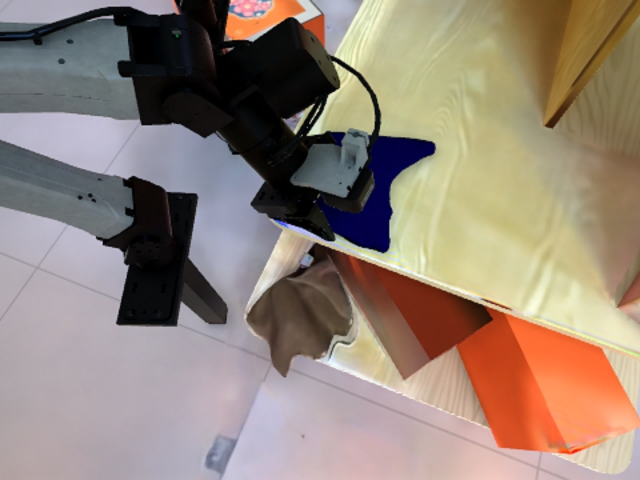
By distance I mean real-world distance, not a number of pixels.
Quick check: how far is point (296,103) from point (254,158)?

Around 74 mm.

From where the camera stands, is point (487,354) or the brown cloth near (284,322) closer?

Point (487,354).

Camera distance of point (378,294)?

Around 705 mm.

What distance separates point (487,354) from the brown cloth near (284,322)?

Around 386 mm.

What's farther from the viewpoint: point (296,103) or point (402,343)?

Point (402,343).

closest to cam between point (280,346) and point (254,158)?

Point (254,158).

